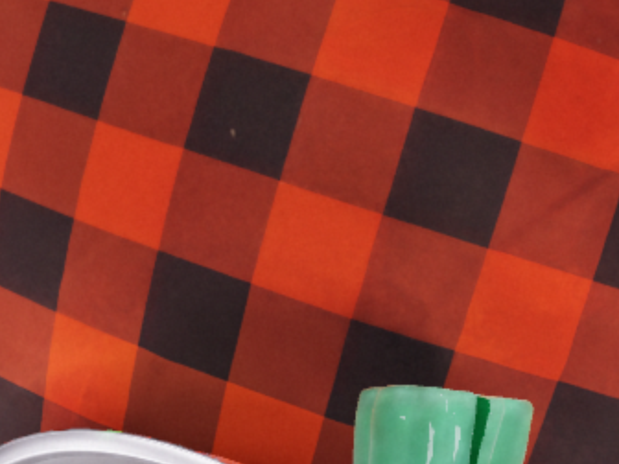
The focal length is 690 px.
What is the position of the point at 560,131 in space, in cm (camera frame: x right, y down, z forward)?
(8.8, -3.6, 23.0)

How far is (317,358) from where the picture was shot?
0.256 m

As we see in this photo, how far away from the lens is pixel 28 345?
0.928 feet

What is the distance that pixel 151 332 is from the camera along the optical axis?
0.269 metres

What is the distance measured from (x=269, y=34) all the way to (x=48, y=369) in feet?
0.544

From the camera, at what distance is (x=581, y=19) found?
8.84 inches

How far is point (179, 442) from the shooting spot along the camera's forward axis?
27.2 cm

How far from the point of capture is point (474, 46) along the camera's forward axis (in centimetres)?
23.4

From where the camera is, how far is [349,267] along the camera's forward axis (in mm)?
250

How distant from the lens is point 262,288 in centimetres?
25.8

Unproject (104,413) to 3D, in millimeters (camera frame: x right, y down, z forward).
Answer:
(-89, 75, 278)

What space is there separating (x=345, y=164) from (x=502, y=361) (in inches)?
3.61

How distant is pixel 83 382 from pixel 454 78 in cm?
19.2

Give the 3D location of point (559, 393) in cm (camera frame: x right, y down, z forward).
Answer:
(9.1, 6.1, 23.9)

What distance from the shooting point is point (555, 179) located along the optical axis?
0.232 m
